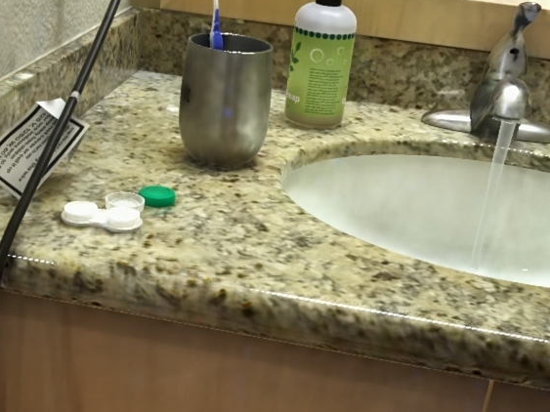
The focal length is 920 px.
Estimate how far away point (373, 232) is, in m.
1.046
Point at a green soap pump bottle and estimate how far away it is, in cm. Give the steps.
Position in the image: (312, 95)
Opposite edges: (313, 127), (327, 6)
Apparent span = sqrt((327 - 313)^2 + (127 - 6)^2) = 122 px
True span: about 12.8 cm
Depth = focal length * true span / apparent span = 920 * 12.8 / 122 = 96.5 cm
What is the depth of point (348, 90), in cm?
112.6
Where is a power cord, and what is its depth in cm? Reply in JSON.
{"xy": [19, 214], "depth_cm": 67.6}
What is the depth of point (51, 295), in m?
0.677
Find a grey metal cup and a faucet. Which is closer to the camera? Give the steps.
Grey metal cup: pixel (242, 70), depth: about 82.6 cm
Faucet: pixel (506, 102), depth: about 92.0 cm
Comparison: 82.6 < 92.0
Answer: grey metal cup
